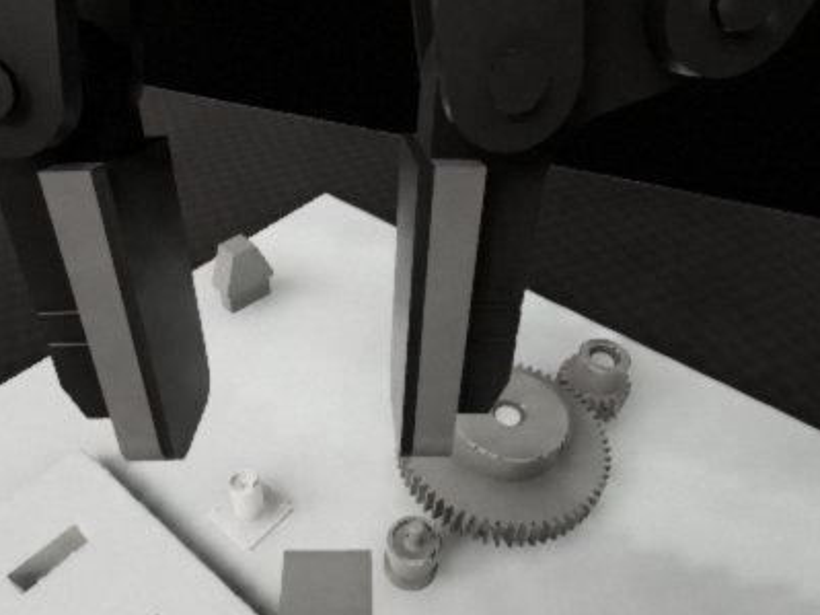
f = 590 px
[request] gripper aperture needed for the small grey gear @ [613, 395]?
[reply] Approximately 2.2 cm.
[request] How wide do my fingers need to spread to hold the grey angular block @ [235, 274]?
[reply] Approximately 2.1 cm.
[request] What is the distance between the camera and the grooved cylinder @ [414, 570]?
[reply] Approximately 14.6 cm.
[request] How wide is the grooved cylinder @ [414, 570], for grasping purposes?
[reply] Approximately 1.3 cm.
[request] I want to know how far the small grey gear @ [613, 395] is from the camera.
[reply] Approximately 18.5 cm.
